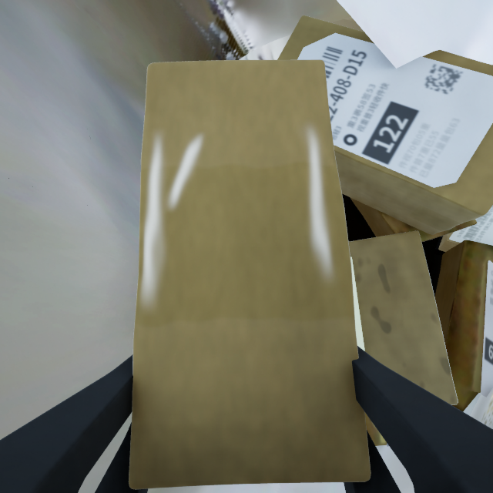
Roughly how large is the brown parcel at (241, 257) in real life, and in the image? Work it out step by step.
Actual size ≈ 12.5 cm
Edge pixels: (235, 60), (250, 483)
Apparent size = √((250 − 235)² + (483 − 60)²) = 423 px
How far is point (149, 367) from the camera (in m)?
0.07
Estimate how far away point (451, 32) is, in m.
0.16
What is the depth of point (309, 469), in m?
0.07
